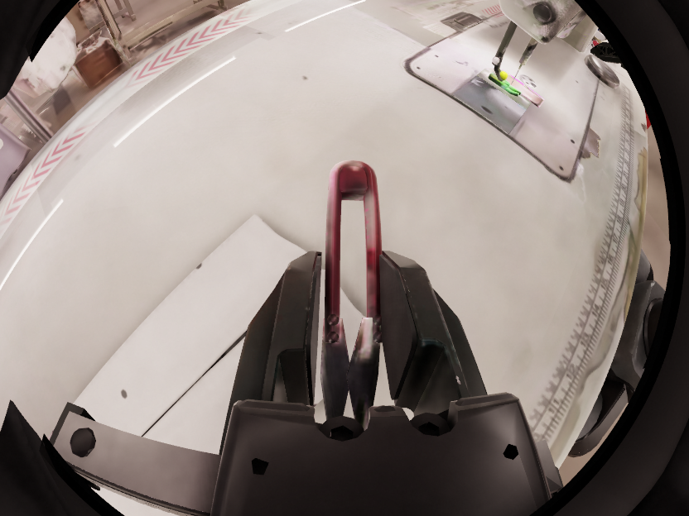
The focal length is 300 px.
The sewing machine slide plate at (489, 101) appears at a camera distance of 224 mm.
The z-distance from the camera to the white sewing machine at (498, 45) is 269 mm.
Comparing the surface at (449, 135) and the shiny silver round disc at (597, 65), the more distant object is the shiny silver round disc at (597, 65).
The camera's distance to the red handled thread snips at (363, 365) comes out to 92 mm.
